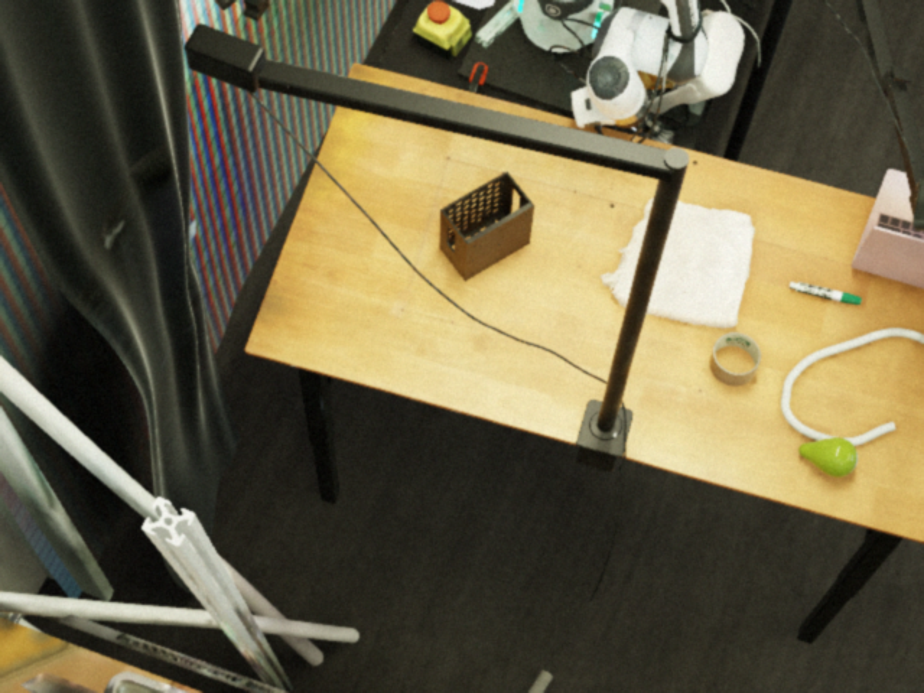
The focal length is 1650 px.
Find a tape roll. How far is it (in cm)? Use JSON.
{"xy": [732, 337], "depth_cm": 272.9}
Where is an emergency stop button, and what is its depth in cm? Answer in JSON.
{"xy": [452, 26], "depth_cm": 307.3}
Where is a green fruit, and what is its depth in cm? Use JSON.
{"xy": [833, 461], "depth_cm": 262.2}
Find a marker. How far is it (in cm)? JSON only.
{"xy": [833, 295], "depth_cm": 278.8}
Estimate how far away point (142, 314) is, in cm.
259.2
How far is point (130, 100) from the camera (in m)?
2.259
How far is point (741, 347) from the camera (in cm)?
275.9
